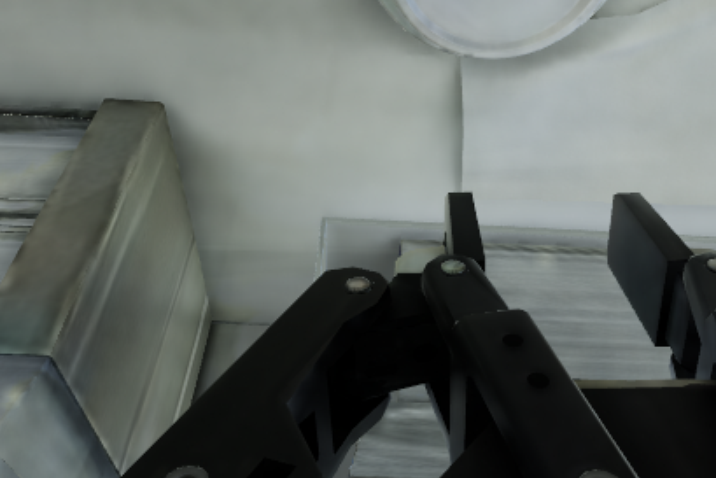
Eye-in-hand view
L/R offset from the jaws to the metal napkin holder at 109,314: 5.4 inches left
range to point 13,4 from gripper tips: 7.8 inches
gripper approach offset of the metal napkin holder at 109,314: 1.3 inches
